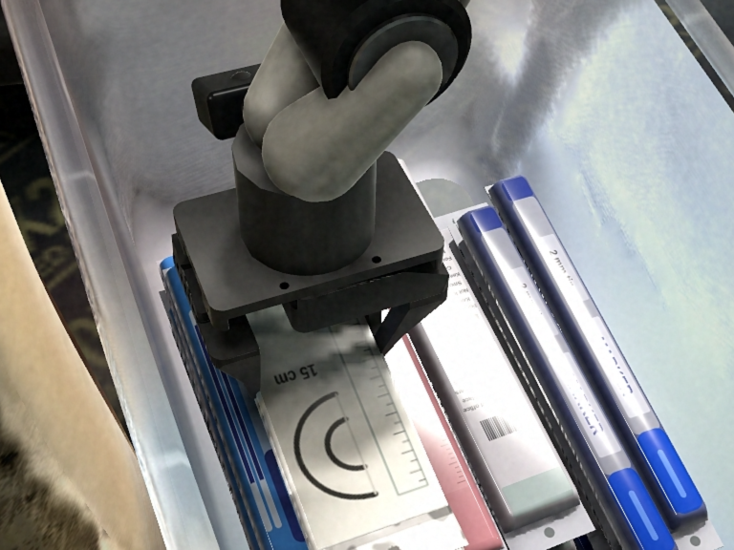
- How much further away from here is the surface at <60, 294> than the surface at <315, 384>?
[1] 0.087 m
[2] 0.151 m
- 2
- Depth estimate for the slim marker pack at <594, 452>, please.
[1] 0.269 m
[2] 0.130 m
[3] 0.556 m
[4] 0.063 m
- 3
- Depth check: which is nearer the camera, the surface at <47, 535> or the surface at <393, 384>?
[1] the surface at <47, 535>
[2] the surface at <393, 384>
- 1
- Which of these is closer to the viewer: the surface at <470, 212> or the surface at <228, 353>?
[1] the surface at <470, 212>
[2] the surface at <228, 353>
- 2
- i need the depth for the surface at <564, 306>
[1] 0.284 m
[2] 0.601 m
- 2
- Please give distance of the slim marker pack at <594, 452> from the surface at <393, 384>.
[1] 0.053 m
[2] 0.104 m
- 2
- distance the surface at <60, 294> and the surface at <470, 212>
[1] 0.427 m
[2] 0.253 m
- 2
